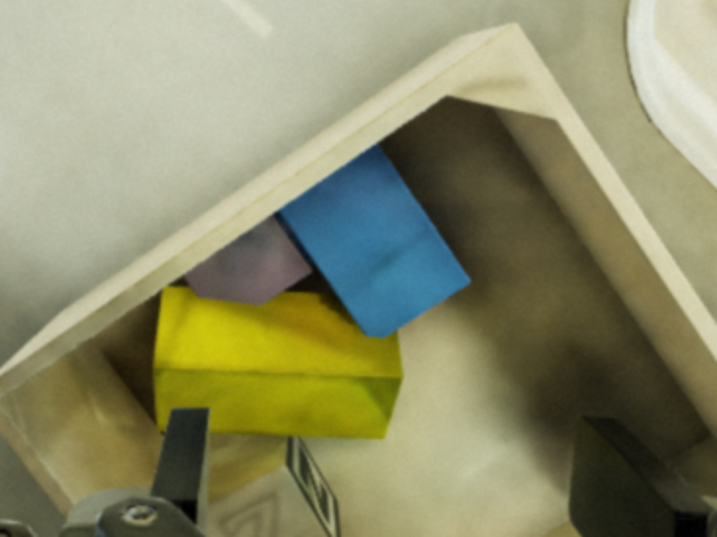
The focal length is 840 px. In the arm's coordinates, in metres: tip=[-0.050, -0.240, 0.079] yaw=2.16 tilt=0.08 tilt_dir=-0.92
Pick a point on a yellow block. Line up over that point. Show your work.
Yellow block: at (343, 381)
Spot straight below the gripper: (373, 384)
Gap right in the image ≈ -0.007 m
Gap up in the image ≈ 0.001 m
Image right, in the arm's axes = (cos(yaw), sin(yaw)) = (cos(2.16), sin(2.16)) = (-0.556, 0.831)
Image up, in the arm's axes = (-sin(yaw), cos(yaw)) = (-0.831, -0.556)
Move = gap right × image right + gap up × image up = -0.007 × (-0.556, 0.831) + 0.001 × (-0.831, -0.556) = (0.003, -0.006) m
Goal = tip + move = (-0.050, -0.240) + (0.003, -0.006) = (-0.047, -0.246) m
Distance to move = √(0.003² + (-0.006)²) = 0.007 m
Lined up already (within 0.02 m)? 0.007 < 0.02, so yes
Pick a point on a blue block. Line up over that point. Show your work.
Blue block: at (379, 292)
Spot straight below the gripper: (373, 384)
Gap right in the image ≈ 0.001 m
Gap up in the image ≈ 0.021 m
Image right, in the arm's axes = (cos(yaw), sin(yaw)) = (cos(2.16), sin(2.16)) = (-0.556, 0.831)
Image up, in the arm's axes = (-sin(yaw), cos(yaw)) = (-0.831, -0.556)
Move = gap right × image right + gap up × image up = 0.001 × (-0.556, 0.831) + 0.021 × (-0.831, -0.556) = (-0.018, -0.011) m
Goal = tip + move = (-0.050, -0.240) + (-0.018, -0.011) = (-0.068, -0.251) m
Distance to move = √((-0.018)² + (-0.011)²) = 0.021 m
Lined up already (within 0.02 m)? 0.021 ≥ 0.02, so no
